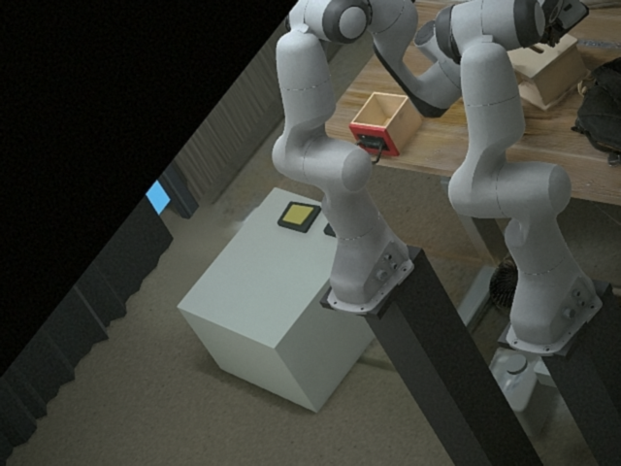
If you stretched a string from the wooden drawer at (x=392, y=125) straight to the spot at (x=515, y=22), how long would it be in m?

roughly 0.89 meters

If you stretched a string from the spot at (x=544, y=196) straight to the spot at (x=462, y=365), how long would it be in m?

roughly 0.89 meters

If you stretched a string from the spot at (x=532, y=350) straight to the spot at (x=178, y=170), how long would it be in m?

roughly 2.48 meters

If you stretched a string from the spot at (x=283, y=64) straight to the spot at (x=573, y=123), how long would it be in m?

roughly 0.79 meters

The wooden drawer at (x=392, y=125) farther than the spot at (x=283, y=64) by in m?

roughly 0.58 meters

